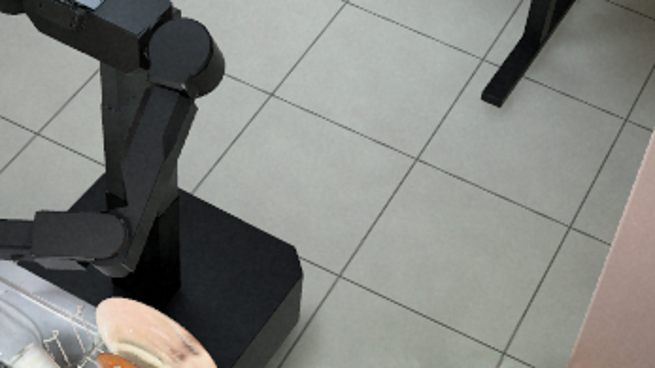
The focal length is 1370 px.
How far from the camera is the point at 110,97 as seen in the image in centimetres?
287.0

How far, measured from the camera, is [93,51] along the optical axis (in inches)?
101.03

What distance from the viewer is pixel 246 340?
3.300 metres

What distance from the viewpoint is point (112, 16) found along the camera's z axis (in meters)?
2.495

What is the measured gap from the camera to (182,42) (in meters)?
2.470

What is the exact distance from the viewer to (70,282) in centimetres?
337.6

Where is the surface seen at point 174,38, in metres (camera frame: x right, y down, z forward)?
(-0.274, -0.262, 2.474)

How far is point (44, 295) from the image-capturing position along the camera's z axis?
2.635 metres

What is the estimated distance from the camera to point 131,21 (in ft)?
8.168

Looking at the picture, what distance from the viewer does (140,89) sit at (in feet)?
9.175

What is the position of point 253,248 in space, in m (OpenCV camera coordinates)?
(-0.185, 0.162, 3.482)
